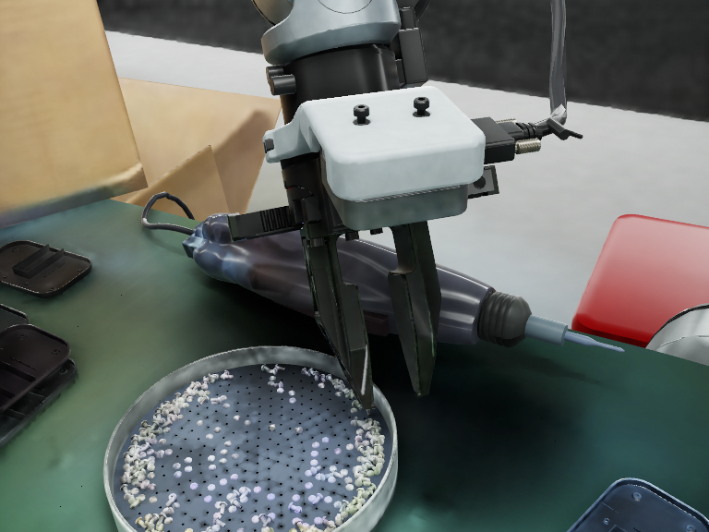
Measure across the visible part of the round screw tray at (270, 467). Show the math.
Actual size ≈ 12.1 cm
Edge pixels: (110, 438), (396, 438)
Apparent size = 396 − 110 = 286 px
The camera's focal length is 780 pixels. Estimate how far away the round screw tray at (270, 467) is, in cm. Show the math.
Depth = focal length × actual size ÷ apparent size = 780 × 12.1 ÷ 286 = 33.0 cm
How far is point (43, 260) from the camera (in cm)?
46.2
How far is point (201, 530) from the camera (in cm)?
29.2
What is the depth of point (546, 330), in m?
0.352
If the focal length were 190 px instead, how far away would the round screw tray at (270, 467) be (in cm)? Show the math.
Depth = focal length × actual size ÷ apparent size = 190 × 12.1 ÷ 286 = 8.0 cm
